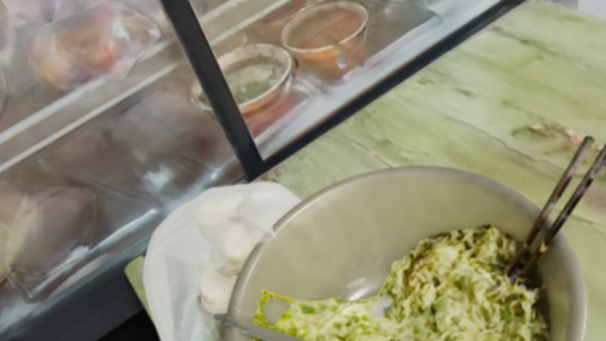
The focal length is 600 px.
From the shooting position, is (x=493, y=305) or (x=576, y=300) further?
(x=493, y=305)

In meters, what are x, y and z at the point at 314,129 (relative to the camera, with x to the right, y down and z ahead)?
(0.019, -0.066, 0.971)

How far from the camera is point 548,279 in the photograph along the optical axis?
54.3 centimetres

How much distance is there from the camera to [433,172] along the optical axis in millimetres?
631

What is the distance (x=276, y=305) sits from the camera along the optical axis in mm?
629

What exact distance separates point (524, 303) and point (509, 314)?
1.9 cm

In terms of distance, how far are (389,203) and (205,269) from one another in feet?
0.812

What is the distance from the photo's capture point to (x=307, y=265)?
0.663 meters

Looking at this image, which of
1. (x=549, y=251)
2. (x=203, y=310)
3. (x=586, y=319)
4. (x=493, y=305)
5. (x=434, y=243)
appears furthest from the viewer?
(x=203, y=310)

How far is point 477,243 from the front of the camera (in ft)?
2.036

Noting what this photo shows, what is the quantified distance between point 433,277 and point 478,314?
0.196ft

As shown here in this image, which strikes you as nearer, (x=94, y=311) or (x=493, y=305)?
(x=493, y=305)

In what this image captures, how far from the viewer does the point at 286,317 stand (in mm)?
635

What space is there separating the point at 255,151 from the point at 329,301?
0.316 metres

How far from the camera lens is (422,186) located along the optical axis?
0.643 meters

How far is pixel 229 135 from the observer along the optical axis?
2.881ft

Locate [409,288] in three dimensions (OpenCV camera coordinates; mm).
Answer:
(115, 128, 655)

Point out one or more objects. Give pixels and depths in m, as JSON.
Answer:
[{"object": "chopsticks", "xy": [591, 176], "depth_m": 0.482}, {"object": "metal filling spatula", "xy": [283, 339], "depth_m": 0.591}]
